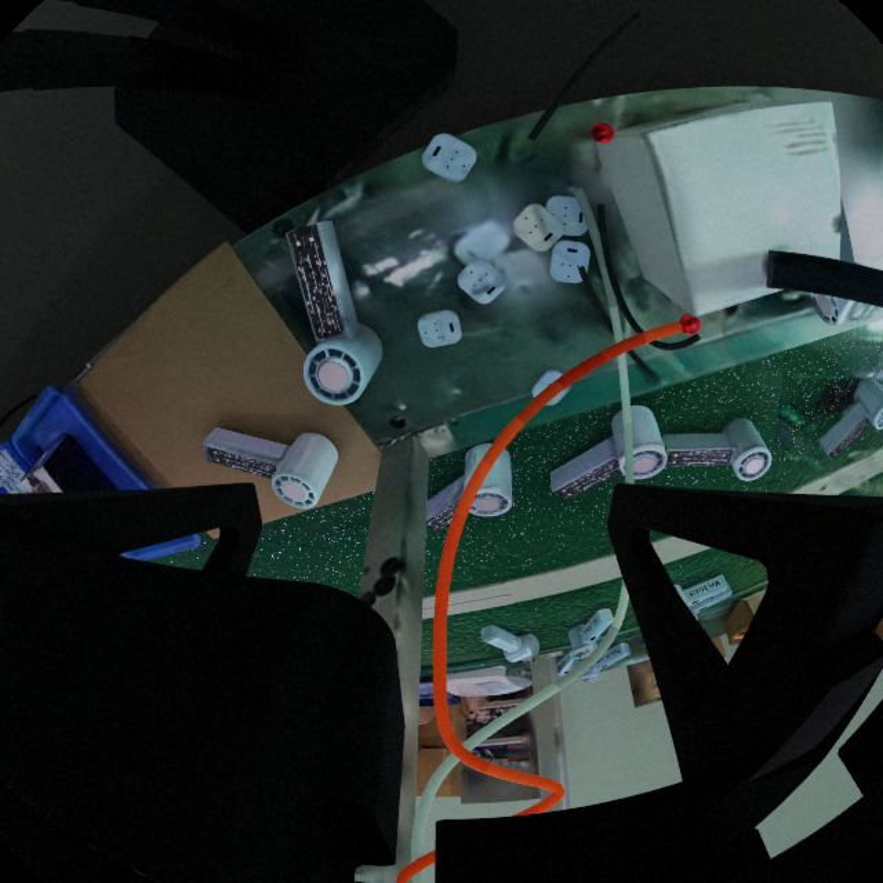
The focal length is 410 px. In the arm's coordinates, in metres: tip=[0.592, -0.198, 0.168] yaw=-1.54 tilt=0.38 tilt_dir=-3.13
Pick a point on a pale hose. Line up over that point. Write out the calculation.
Pale hose: at (611, 632)
Where the gripper would land: (441, 253)
Offset right in the picture: about 0.138 m
Offset up in the picture: about -0.216 m
Picture right, in the arm's axes = (cos(yaw), sin(yaw)) = (cos(-1.54), sin(-1.54)) = (0.031, -1.000)
Picture up, in the arm's axes = (-sin(yaw), cos(yaw)) = (1.000, 0.031)
Move = offset right * picture right + offset up * picture up = 0.138 * (0.031, -1.000) + (-0.216) * (1.000, 0.031) = (-0.212, -0.145) m
Goal = tip + move = (0.592, -0.198) + (-0.212, -0.145) = (0.380, -0.343) m
Distance to move = sqrt((-0.212)^2 + (-0.145)^2) = 0.257 m
Lined up before moving (within 0.02 m)? 0.257 >= 0.02, so no
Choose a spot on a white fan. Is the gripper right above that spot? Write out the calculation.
White fan: at (349, 374)
Where the gripper would land: (441, 253)
Offset right in the picture: about -0.068 m
Offset up in the picture: about -0.074 m
Picture right, in the arm's axes = (cos(yaw), sin(yaw)) = (cos(-1.54), sin(-1.54)) = (0.031, -1.000)
Picture up, in the arm's axes = (-sin(yaw), cos(yaw)) = (1.000, 0.031)
Move = offset right * picture right + offset up * picture up = -0.068 * (0.031, -1.000) + (-0.074) * (1.000, 0.031) = (-0.076, 0.066) m
Goal = tip + move = (0.592, -0.198) + (-0.076, 0.066) = (0.516, -0.132) m
Distance to move = sqrt((-0.076)^2 + 0.066^2) = 0.101 m
Lined up (within 0.02 m)? 0.101 >= 0.02, so no
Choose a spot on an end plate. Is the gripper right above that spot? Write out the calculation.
End plate: at (531, 232)
Where the gripper would land: (441, 253)
Offset right in the picture: about 0.072 m
Offset up in the picture: about 0.022 m
Picture right, in the arm's axes = (cos(yaw), sin(yaw)) = (cos(-1.54), sin(-1.54)) = (0.031, -1.000)
Picture up, in the arm's axes = (-sin(yaw), cos(yaw)) = (1.000, 0.031)
Move = offset right * picture right + offset up * picture up = 0.072 * (0.031, -1.000) + 0.022 * (1.000, 0.031) = (0.024, -0.071) m
Goal = tip + move = (0.592, -0.198) + (0.024, -0.071) = (0.616, -0.269) m
Distance to move = sqrt(0.024^2 + (-0.071)^2) = 0.075 m
Lined up (within 0.02 m)? 0.075 >= 0.02, so no
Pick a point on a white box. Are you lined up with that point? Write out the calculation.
White box: at (771, 181)
Where the gripper would land: (441, 253)
Offset right in the picture: about 0.219 m
Offset up in the picture: about 0.105 m
Picture right, in the arm's axes = (cos(yaw), sin(yaw)) = (cos(-1.54), sin(-1.54)) = (0.031, -1.000)
Picture up, in the arm's axes = (-sin(yaw), cos(yaw)) = (1.000, 0.031)
Move = offset right * picture right + offset up * picture up = 0.219 * (0.031, -1.000) + 0.105 * (1.000, 0.031) = (0.112, -0.216) m
Goal = tip + move = (0.592, -0.198) + (0.112, -0.216) = (0.704, -0.414) m
Distance to move = sqrt(0.112^2 + (-0.216)^2) = 0.243 m
Lined up (within 0.02 m)? 0.243 >= 0.02, so no
